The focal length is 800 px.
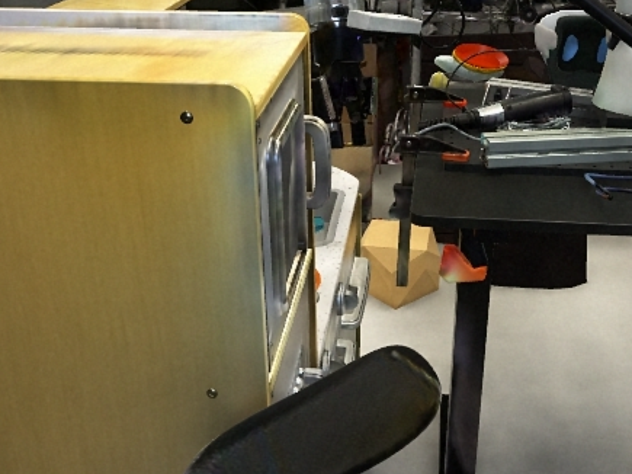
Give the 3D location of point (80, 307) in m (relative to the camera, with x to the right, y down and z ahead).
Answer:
(-0.201, 0.060, 0.704)

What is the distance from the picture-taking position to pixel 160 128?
24.41 inches

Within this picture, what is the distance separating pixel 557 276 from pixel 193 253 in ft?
6.023

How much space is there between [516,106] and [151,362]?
0.761 meters

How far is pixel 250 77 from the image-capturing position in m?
0.684

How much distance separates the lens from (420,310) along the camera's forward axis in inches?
88.55

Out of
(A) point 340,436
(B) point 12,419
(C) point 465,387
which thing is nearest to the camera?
(A) point 340,436

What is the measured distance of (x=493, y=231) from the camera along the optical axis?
1051 mm

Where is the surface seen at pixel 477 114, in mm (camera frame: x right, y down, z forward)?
(253, -193, 1241)

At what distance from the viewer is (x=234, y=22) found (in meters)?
0.850

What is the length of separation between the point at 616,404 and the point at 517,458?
0.319 meters

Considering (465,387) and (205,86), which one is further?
(465,387)

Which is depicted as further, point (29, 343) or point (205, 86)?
point (29, 343)

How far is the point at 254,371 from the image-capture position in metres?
0.710

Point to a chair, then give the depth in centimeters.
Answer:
[260,447], 57.0 centimeters

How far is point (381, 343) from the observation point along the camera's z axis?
2.107 m

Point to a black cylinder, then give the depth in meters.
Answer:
(513, 106), 1.239 meters

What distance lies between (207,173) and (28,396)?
29.0 cm

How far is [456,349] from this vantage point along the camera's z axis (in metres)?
1.397
